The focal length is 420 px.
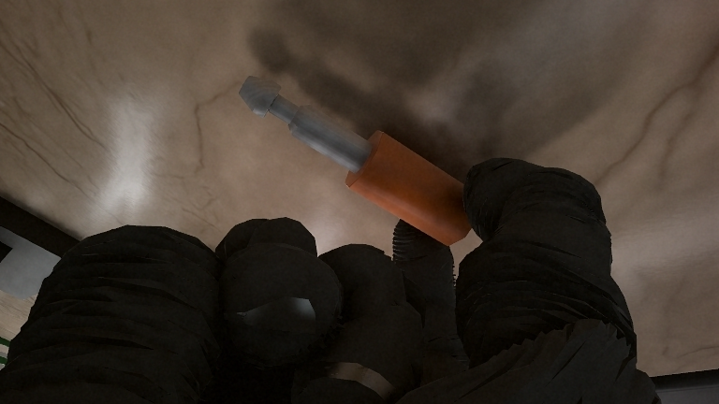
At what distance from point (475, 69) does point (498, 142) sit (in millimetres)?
22

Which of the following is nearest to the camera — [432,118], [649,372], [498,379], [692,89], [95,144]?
[498,379]

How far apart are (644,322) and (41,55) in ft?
0.729

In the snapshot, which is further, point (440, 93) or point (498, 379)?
point (440, 93)

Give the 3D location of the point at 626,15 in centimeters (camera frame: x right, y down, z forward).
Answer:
(4.9, -3.4, 7.7)

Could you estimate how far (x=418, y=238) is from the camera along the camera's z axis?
0.125 meters

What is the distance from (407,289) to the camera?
0.231 feet

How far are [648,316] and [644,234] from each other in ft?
0.169

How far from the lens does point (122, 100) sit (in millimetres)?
133

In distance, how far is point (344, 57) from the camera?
0.099 meters

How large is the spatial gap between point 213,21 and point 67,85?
0.220 ft

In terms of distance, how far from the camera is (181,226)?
19.2 cm

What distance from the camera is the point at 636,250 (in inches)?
4.97

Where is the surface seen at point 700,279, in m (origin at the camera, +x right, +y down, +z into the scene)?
(0.105, 0.024, 0.129)

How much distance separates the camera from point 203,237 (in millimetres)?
195

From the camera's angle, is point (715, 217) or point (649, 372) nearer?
point (715, 217)

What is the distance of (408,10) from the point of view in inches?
3.41
